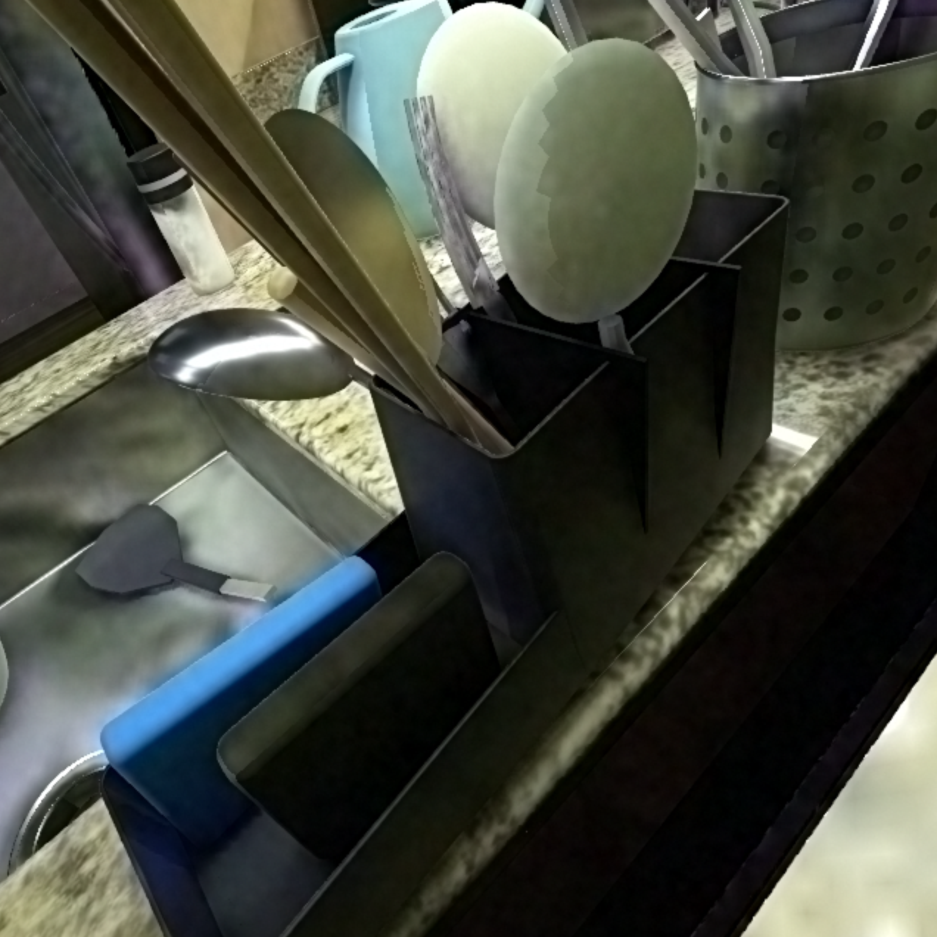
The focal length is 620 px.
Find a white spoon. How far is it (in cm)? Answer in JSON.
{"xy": [610, 148], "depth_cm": 14.9}
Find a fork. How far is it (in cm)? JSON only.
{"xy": [448, 224], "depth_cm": 21.5}
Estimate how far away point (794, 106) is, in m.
0.258
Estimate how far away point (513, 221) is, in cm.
16.4
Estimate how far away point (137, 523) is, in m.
0.613
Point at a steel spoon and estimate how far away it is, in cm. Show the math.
Position in the image: (254, 363)
Edges: (151, 344), (354, 363)
Span in the image = sqrt((354 - 151)^2 + (363 - 344)^2) = 204 px
Physical span ≈ 6.7 cm
Distance from the camera = focal length * physical span / span in the image = 620 * 6.7 / 204 = 20.4 cm
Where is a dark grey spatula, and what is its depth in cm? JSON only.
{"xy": [123, 566], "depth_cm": 57.4}
